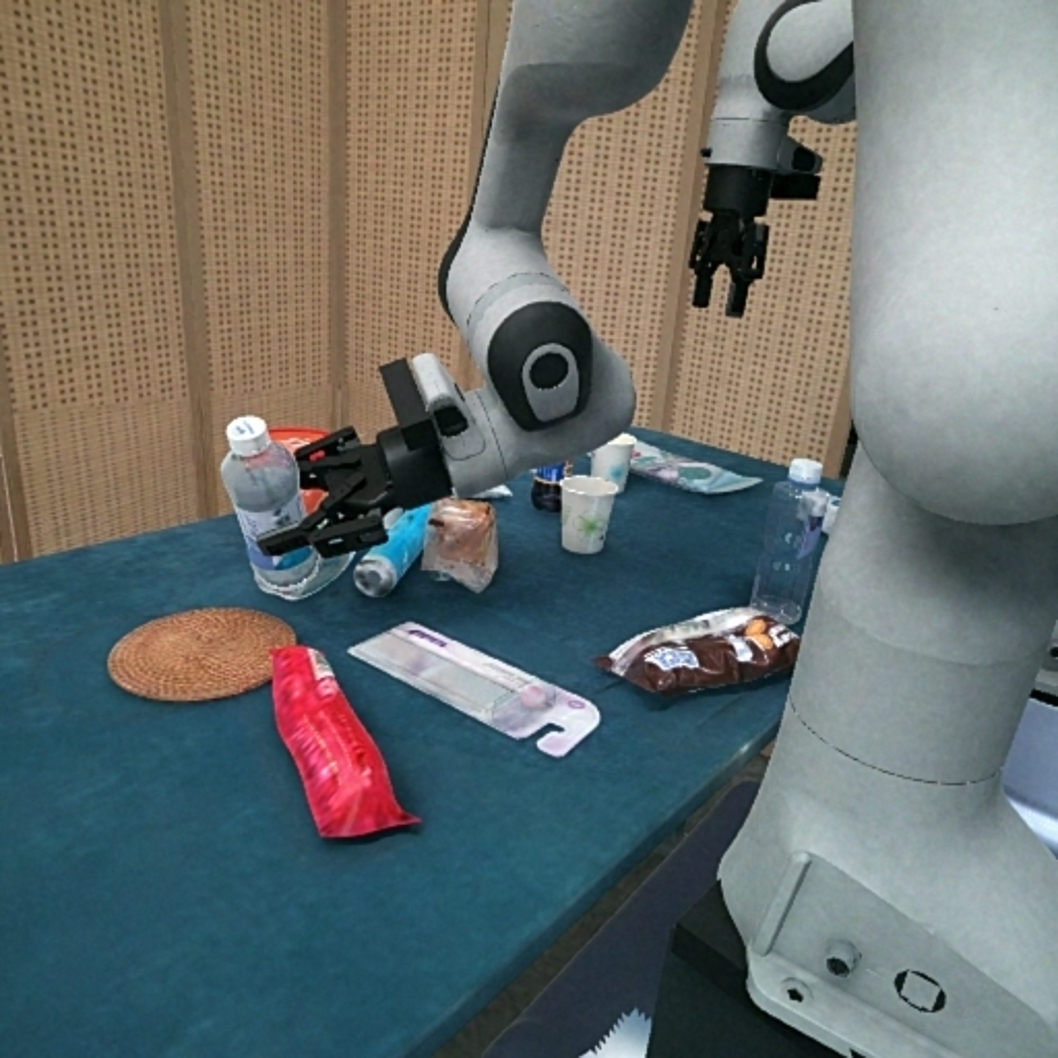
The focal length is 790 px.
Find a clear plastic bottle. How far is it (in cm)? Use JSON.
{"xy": [796, 494], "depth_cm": 81.5}
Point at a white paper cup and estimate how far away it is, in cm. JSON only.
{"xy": [587, 517], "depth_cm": 98.9}
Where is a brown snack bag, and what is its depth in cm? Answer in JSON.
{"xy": [670, 672], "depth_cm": 69.5}
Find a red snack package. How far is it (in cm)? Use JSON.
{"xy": [304, 691], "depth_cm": 62.6}
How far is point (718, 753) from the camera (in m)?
0.647
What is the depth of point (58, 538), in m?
1.596
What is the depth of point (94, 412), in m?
1.606
